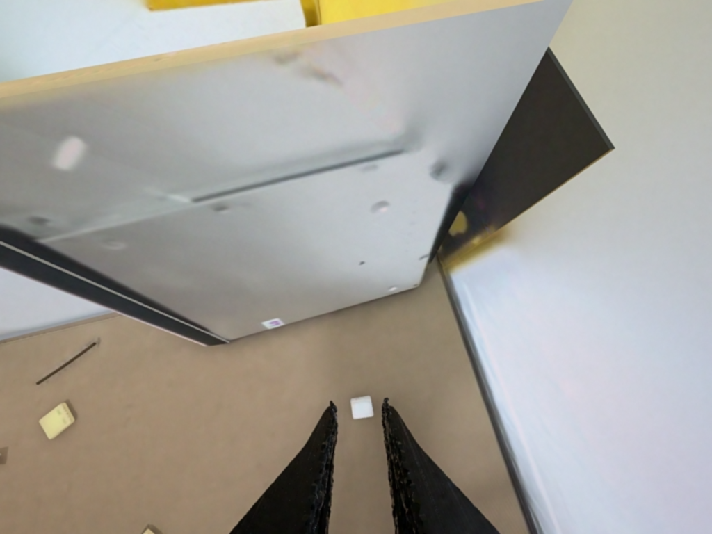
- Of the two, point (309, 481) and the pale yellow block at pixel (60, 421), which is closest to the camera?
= point (309, 481)
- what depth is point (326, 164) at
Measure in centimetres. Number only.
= 6.6
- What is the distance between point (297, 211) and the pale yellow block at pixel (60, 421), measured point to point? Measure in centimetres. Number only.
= 20.2
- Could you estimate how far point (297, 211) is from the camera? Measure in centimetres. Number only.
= 7.7
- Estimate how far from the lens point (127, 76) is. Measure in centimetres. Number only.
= 4.2
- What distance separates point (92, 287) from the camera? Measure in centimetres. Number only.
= 8.0
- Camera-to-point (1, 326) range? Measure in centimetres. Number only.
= 13.2
